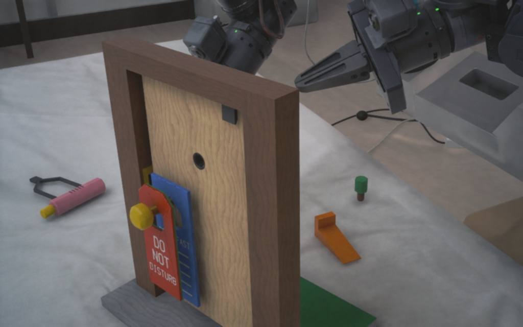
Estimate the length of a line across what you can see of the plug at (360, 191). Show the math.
Actual size ≈ 3.7 cm
Endpoints: (360, 201), (361, 175)
Size in pixels = √((361 - 360)² + (201 - 175)²) = 26 px
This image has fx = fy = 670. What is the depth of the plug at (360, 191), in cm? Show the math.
Depth = focal length · actual size / size in pixels = 670 · 3.7 / 26 = 95.3 cm
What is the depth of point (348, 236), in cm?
87.5
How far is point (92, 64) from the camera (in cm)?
152.9
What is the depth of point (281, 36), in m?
0.731
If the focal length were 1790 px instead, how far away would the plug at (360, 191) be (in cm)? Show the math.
Depth = focal length · actual size / size in pixels = 1790 · 3.7 / 26 = 254.7 cm
